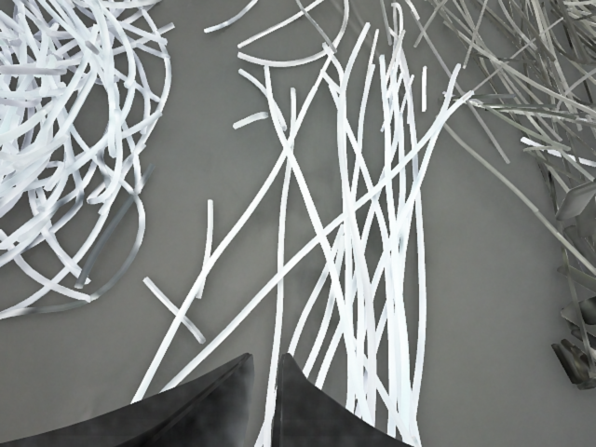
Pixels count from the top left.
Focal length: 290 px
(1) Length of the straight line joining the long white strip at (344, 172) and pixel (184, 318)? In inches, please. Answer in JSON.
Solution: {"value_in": 5.4}
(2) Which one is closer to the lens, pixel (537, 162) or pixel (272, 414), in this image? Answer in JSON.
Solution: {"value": "pixel (272, 414)"}
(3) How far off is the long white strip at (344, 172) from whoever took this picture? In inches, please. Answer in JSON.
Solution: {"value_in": 7.3}
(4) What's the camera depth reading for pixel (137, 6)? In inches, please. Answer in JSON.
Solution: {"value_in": 10.8}
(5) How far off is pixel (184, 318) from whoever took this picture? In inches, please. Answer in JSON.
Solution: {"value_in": 7.2}
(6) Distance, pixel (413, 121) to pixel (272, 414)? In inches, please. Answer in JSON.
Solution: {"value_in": 9.5}
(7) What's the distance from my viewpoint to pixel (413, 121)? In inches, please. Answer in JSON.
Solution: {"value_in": 9.8}
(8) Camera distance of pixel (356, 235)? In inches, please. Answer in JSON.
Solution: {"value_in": 6.7}
